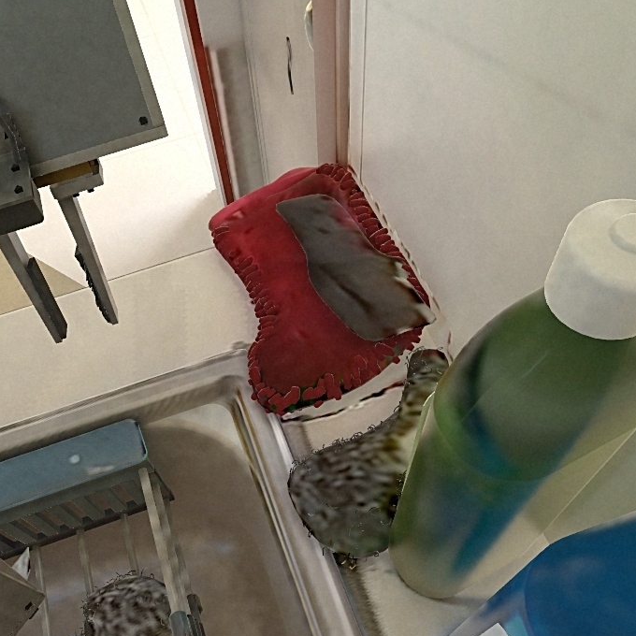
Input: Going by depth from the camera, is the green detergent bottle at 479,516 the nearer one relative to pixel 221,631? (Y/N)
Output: Y
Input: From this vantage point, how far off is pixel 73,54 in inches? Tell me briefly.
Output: Roughly 11.2 in from the viewpoint.
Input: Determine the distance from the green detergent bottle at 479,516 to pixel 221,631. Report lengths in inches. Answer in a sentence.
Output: I get 14.7 in.
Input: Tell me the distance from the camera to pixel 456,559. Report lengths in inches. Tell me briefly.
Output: About 11.0 in.
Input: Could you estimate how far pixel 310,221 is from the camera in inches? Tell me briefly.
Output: Depth: 18.3 in.
